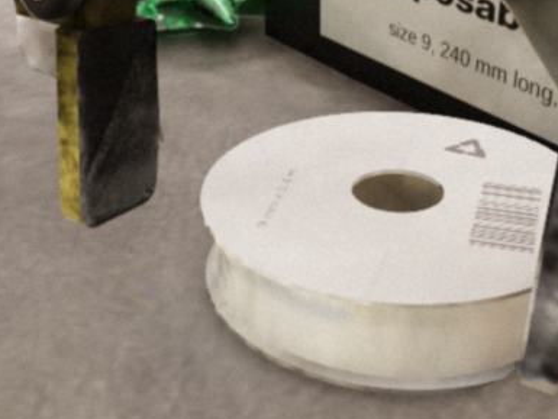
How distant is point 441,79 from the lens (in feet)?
0.88

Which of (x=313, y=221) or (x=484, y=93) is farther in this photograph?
(x=484, y=93)

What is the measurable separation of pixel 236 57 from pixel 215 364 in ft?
0.56

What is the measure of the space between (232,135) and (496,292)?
0.12 m

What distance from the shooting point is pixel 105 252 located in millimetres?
212

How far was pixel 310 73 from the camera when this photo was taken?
12.28 inches

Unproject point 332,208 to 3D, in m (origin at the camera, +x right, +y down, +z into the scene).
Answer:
(0.011, 0.000, 0.189)

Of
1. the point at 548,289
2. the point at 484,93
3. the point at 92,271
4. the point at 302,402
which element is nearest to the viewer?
the point at 548,289

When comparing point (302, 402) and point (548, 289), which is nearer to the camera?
point (548, 289)

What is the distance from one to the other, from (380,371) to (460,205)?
0.04 metres

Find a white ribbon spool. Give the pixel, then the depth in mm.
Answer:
[397,196], 209 mm

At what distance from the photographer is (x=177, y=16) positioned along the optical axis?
33.1 cm

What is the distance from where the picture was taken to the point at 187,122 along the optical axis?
0.27 metres

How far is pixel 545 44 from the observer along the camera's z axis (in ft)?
0.38

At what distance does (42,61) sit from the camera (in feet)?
0.57

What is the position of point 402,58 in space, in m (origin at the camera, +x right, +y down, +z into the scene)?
(0.037, -0.046, 0.281)

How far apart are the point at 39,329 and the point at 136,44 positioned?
0.06m

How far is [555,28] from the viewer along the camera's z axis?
0.12m
